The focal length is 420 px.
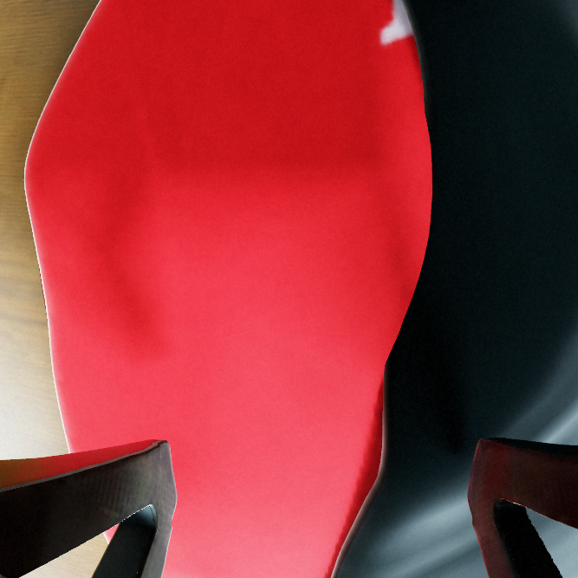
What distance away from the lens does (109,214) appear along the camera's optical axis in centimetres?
9.8

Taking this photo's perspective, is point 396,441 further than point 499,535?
Yes

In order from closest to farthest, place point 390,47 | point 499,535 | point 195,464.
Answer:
1. point 499,535
2. point 390,47
3. point 195,464

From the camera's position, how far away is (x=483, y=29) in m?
0.068

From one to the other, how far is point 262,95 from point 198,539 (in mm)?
124

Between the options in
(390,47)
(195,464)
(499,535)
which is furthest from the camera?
(195,464)

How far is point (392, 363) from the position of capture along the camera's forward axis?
9.5 centimetres

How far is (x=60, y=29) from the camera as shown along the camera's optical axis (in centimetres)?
10.8

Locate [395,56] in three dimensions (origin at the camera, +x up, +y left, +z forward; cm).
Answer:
(5.1, -2.3, 8.2)

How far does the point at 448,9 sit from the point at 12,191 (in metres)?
0.136

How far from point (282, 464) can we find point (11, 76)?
149 mm

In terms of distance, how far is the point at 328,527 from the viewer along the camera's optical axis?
109 mm

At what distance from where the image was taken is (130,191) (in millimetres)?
94

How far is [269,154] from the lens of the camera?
88mm

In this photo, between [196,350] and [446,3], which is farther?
[196,350]

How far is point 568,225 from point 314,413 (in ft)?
0.238

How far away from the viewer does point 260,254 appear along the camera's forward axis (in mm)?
92

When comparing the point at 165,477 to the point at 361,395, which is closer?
the point at 165,477

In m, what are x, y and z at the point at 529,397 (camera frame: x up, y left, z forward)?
(-0.025, -0.053, 0.082)

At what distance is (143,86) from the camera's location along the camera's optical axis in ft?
0.281

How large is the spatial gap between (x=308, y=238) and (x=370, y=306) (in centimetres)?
2.0

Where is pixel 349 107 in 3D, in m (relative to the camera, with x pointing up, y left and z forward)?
(0.039, -0.013, 0.085)

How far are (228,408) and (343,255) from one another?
0.150 ft
